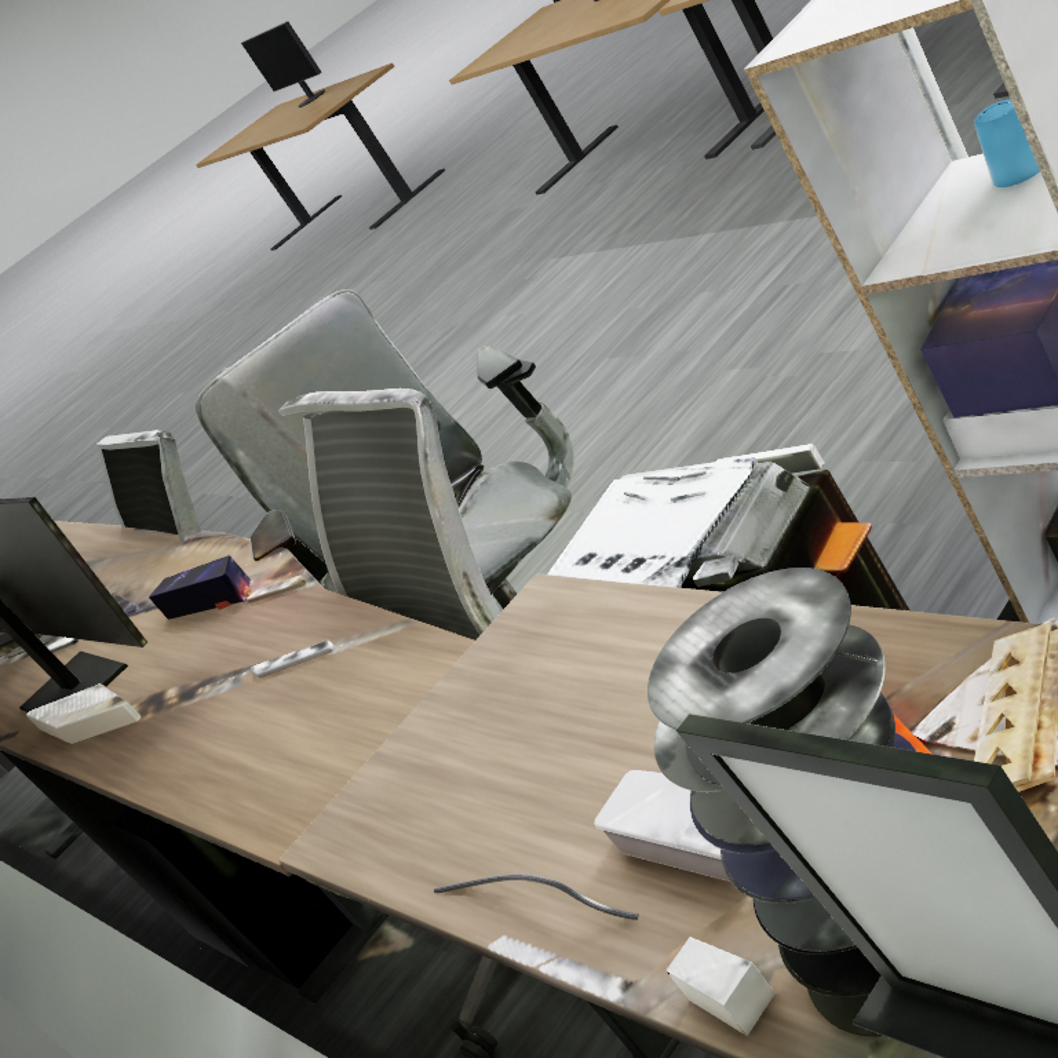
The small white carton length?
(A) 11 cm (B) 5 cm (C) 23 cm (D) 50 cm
(A) 11 cm
